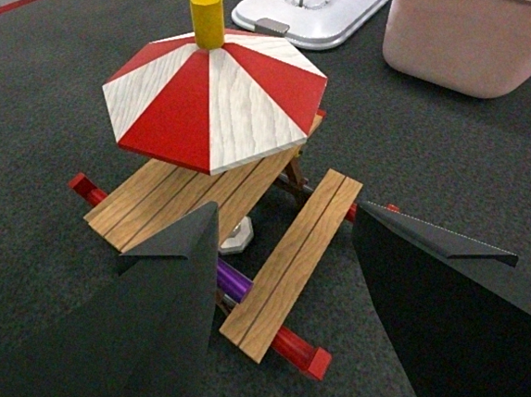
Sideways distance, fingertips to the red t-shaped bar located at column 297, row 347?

Around 2.8cm to the right.

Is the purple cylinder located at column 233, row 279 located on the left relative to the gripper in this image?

yes

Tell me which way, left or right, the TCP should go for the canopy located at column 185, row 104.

That's left.

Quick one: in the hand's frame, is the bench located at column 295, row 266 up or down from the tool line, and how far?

Move the gripper 10.7cm down.

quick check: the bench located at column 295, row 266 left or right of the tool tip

Should be right.

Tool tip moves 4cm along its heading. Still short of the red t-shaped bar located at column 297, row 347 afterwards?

yes

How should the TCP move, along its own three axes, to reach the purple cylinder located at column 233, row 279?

Move the gripper 1.3cm to the left, 8.4cm down and 7.6cm forward.

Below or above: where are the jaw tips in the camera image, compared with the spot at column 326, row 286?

In the camera image, the jaw tips are above the spot at column 326, row 286.

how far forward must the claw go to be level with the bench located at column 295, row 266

Estimated 11.3cm.

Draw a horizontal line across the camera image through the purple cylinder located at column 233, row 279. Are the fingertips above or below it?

In the camera image, the fingertips are above the purple cylinder located at column 233, row 279.

